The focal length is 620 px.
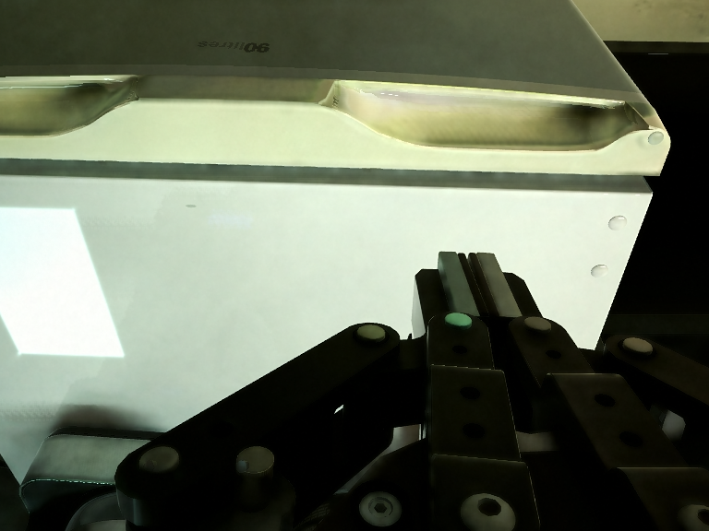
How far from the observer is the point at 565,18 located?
1.459ft

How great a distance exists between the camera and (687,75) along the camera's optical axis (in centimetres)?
109.7

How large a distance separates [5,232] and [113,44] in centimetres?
13.4

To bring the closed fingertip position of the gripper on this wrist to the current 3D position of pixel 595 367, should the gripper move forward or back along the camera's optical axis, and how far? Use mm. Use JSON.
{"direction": "back", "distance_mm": 50}

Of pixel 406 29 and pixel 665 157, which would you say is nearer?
pixel 665 157

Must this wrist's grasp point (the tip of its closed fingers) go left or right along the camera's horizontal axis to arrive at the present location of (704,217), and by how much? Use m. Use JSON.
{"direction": "right", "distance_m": 0.675}

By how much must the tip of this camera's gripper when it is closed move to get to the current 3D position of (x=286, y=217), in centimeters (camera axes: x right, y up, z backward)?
(-7.0, 3.5, -19.9)

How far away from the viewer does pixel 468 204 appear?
0.36m

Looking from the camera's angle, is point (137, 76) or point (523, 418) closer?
point (523, 418)

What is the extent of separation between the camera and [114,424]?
511 mm

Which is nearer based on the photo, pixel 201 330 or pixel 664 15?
pixel 201 330

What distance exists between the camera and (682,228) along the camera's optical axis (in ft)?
3.95

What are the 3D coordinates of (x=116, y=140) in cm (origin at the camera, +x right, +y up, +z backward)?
(-13.1, 6.9, -34.3)

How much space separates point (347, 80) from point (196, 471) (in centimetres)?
28.6

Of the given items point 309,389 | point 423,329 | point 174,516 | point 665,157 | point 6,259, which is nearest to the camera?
point 174,516

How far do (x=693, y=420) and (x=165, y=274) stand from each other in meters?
0.35

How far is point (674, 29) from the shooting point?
110.4cm

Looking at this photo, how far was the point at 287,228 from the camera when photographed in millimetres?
375

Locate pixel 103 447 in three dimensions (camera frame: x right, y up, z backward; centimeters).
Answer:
(-20.1, -14.6, -49.8)

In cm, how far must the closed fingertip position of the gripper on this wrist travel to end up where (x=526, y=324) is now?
4.6

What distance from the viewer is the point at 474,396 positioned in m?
0.10

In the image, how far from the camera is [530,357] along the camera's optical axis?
0.12m

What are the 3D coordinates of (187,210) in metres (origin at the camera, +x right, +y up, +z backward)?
(-0.099, 0.033, -0.370)

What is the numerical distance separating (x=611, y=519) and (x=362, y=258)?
0.31 meters

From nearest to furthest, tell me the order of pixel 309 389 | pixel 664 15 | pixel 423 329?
pixel 309 389 < pixel 423 329 < pixel 664 15

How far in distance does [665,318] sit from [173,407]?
458mm

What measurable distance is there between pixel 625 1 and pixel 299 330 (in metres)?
0.97
